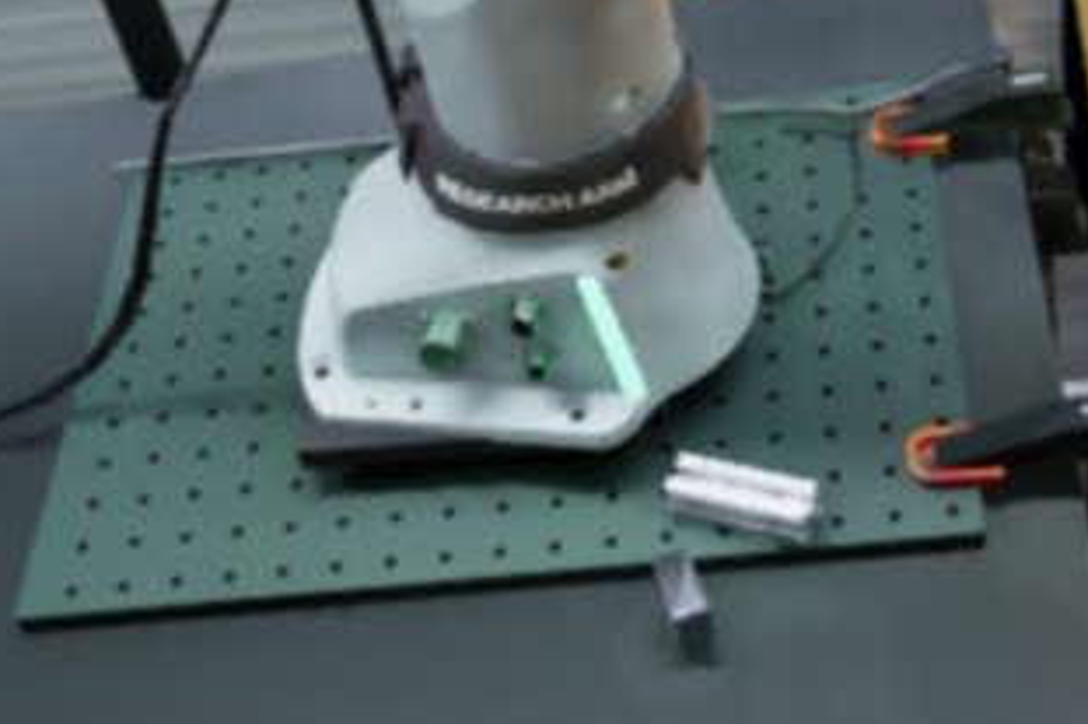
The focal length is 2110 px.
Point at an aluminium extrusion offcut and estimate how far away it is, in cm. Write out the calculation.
Position in the image: (757, 501)
Opposite edges: (668, 482), (818, 516)
Span in the image = √((818 − 668)² + (516 − 482)²) = 154 px
Real span ≈ 6.7 cm
Distance from the camera = focal length × real span ÷ span in the image = 2110 × 6.7 ÷ 154 = 91.8 cm
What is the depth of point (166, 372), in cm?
107.7
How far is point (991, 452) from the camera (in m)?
0.925
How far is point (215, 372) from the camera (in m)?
1.071
